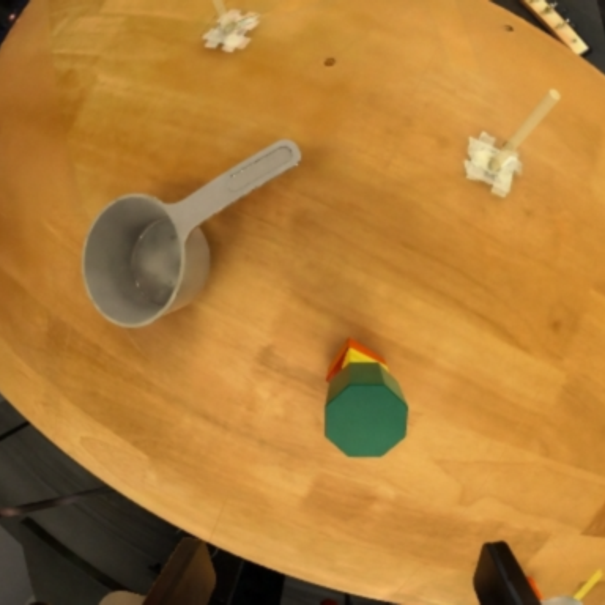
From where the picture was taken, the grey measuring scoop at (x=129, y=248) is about 239 mm away.
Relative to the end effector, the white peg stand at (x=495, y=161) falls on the right.
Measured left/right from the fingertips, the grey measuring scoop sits 174 mm to the left.
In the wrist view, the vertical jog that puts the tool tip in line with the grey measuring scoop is 115 mm up.
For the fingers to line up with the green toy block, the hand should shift 4 mm to the right.
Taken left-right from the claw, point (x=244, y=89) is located 83 mm to the left.
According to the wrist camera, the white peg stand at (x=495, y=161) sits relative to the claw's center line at 176 mm up.
